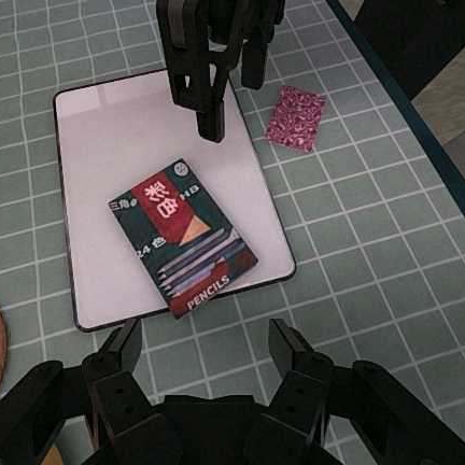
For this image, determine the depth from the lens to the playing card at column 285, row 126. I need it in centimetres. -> Approx. 29.4 cm
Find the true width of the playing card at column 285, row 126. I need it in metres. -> Approx. 0.056 m
